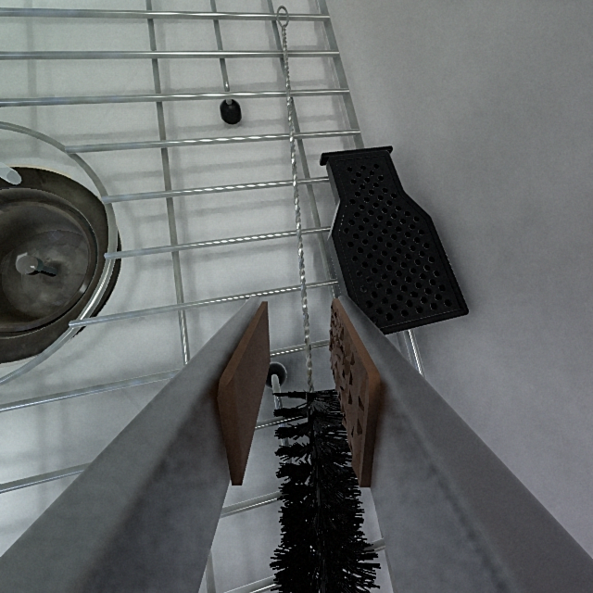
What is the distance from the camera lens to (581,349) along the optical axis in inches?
2.82

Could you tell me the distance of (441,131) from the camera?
10.8 cm

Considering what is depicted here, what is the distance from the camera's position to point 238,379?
45mm

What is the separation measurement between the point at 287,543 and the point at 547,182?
5.47 inches

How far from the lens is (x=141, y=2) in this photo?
0.156m

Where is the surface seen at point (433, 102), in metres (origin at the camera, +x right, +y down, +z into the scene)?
(0.063, -0.089, 0.109)

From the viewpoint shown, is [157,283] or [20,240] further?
[20,240]

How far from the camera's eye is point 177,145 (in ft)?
0.384

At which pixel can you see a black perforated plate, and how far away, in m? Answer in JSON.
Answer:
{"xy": [387, 255], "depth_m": 0.109}

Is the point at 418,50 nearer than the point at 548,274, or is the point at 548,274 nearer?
the point at 548,274

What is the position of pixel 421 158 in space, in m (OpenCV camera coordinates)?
(0.064, -0.070, 0.122)

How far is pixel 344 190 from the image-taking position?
0.114 meters

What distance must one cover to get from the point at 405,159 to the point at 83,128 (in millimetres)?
186

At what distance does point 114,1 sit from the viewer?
6.06 inches

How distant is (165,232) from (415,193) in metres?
0.140

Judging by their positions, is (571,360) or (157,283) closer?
(571,360)

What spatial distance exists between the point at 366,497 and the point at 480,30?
201 millimetres

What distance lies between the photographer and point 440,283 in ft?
0.358

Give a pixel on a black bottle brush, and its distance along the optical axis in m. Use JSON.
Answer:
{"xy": [322, 539], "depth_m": 0.075}

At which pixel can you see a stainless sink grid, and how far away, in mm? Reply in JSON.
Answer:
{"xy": [233, 118], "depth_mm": 142}
